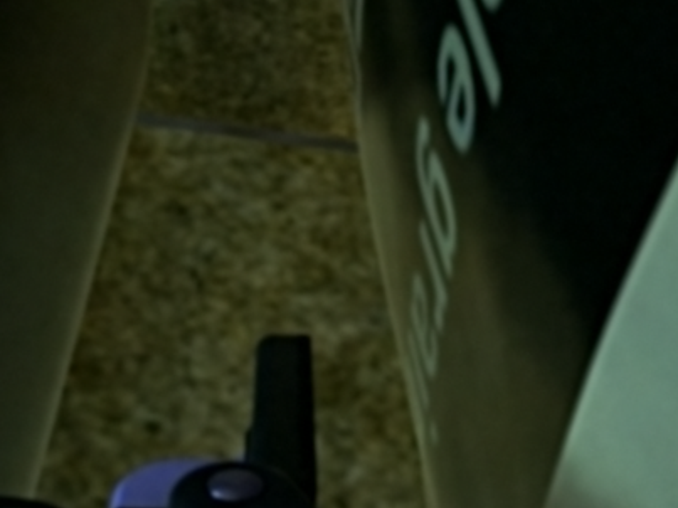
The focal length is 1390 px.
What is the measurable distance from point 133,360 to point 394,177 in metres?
0.320

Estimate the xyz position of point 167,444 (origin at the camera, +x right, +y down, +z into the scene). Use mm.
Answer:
(-62, 69, 501)

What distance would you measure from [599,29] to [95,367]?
0.413m

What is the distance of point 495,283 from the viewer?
162 millimetres

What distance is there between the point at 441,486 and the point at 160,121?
42.3cm

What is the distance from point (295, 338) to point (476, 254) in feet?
0.083

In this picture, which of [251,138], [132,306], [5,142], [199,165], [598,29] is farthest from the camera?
[251,138]

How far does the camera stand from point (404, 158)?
20.4 cm

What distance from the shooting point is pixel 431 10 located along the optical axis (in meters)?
0.173

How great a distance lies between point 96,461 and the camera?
1.611 feet

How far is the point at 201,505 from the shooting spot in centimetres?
11.7

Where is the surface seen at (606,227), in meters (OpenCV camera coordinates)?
(0.024, -0.002, 0.124)

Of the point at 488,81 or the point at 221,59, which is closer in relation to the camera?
the point at 488,81

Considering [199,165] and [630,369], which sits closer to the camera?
[630,369]

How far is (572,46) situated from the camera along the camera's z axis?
0.126 m

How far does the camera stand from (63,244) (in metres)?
0.311

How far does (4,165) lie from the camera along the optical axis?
0.261 meters

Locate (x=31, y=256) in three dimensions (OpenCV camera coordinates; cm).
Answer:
(-6.4, 0.1, 28.6)

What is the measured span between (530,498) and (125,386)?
14.30 inches

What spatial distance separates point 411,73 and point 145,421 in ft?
1.099

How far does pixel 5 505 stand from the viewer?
0.117 meters

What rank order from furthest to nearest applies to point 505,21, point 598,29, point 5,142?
1. point 5,142
2. point 505,21
3. point 598,29

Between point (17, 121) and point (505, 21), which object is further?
point (17, 121)
